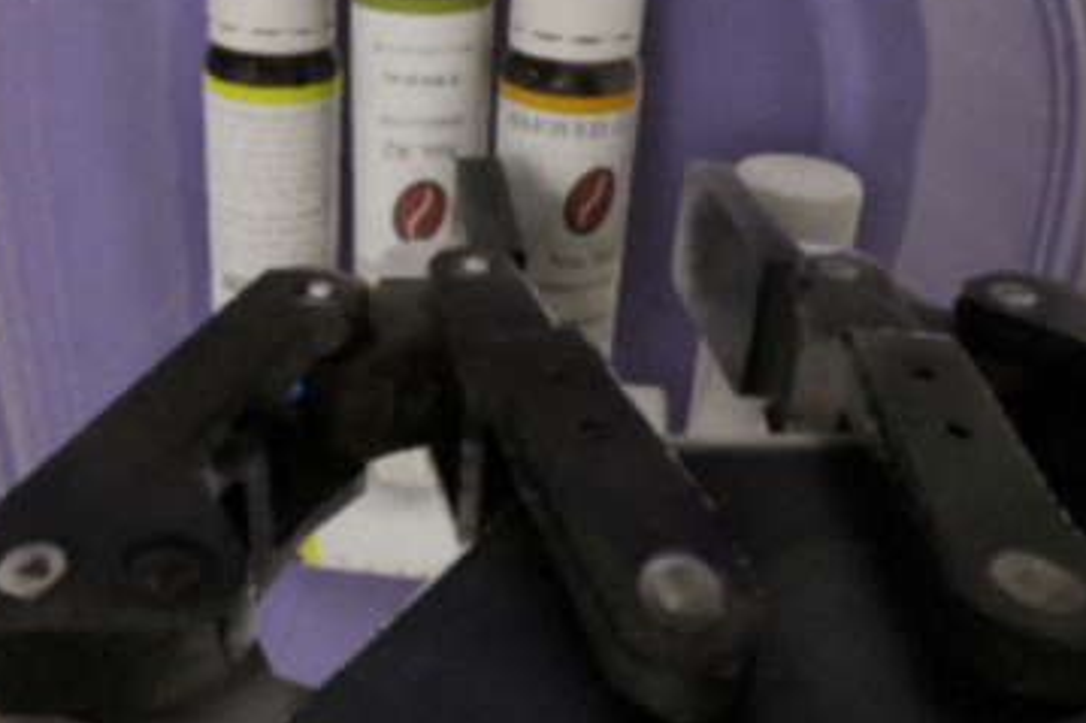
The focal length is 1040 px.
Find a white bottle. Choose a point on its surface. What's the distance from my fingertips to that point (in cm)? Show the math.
Where the fingertips would meet: at (582, 212), depth ~ 17.1 cm
White bottle: at (264, 228), depth ~ 18.3 cm
Forward = object depth - fingertip depth = 18.3 - 17.1 = 1.2 cm
Right of the fingertips ~ -5.4 cm
Down from the fingertips ~ 0.2 cm
Straight-line distance = sqrt(forward**2 + right**2 + down**2) = sqrt(1.2**2 + (-5.4)**2 + 0.2**2) = 5.5 cm
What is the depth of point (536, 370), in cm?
9.6
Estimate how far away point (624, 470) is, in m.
0.08
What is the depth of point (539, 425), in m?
0.09
